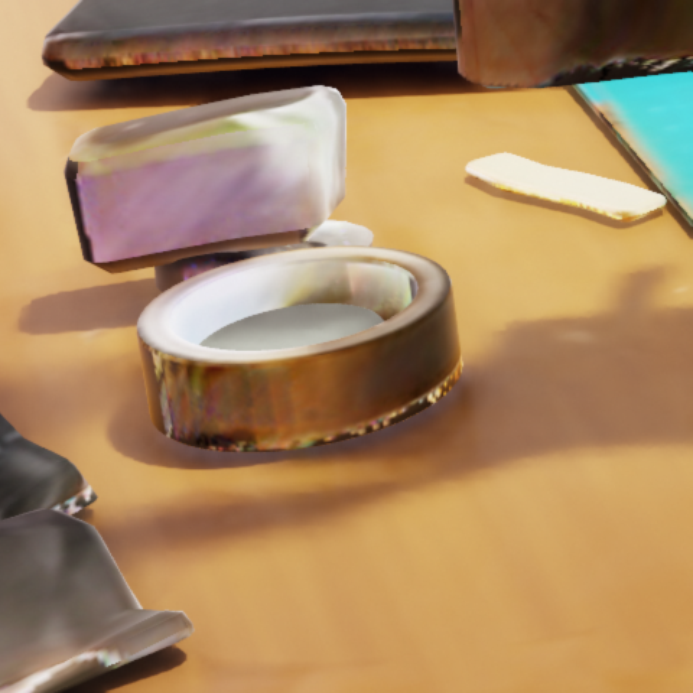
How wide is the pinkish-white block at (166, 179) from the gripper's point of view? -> roughly 2.3 cm
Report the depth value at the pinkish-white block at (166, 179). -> Around 67.9 cm.
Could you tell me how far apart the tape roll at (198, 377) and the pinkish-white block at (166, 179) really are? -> Straight line: 5.9 cm.
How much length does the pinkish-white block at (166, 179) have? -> About 4.3 cm.
